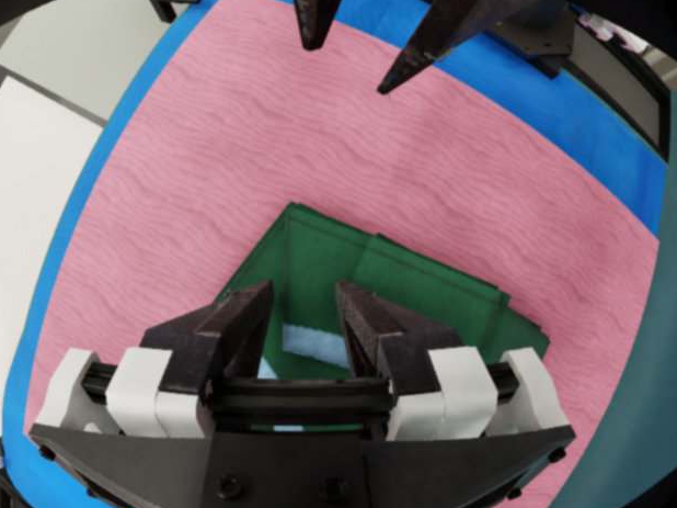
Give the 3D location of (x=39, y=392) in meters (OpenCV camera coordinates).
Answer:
(-0.229, 0.111, 0.170)

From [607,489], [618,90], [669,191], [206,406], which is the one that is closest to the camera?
[206,406]

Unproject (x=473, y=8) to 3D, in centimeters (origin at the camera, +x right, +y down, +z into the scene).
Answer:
(3.8, -6.7, 6.9)

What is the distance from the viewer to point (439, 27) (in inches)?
3.18

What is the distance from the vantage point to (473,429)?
0.252ft

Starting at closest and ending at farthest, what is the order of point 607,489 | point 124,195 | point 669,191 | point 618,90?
point 124,195 → point 607,489 → point 669,191 → point 618,90

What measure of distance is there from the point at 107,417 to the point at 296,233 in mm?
122

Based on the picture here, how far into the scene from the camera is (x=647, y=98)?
0.361 metres

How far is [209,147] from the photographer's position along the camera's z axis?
18.8 centimetres

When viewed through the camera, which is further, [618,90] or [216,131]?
[618,90]

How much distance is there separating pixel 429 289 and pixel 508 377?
0.238 feet

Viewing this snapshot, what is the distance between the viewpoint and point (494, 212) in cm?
20.2

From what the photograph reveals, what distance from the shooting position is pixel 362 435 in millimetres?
102

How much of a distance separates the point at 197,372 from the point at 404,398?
0.051m

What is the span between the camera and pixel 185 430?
7.0 centimetres

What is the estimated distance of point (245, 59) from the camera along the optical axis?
0.630 ft

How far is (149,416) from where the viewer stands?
66mm

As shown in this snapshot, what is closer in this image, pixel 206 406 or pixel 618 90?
pixel 206 406

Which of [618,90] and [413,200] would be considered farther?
[618,90]

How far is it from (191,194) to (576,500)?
54.6 centimetres

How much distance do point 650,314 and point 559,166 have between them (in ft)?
1.005

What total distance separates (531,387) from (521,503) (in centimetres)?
23.1

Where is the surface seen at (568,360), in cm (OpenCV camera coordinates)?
(17.3, 8.2, 20.4)
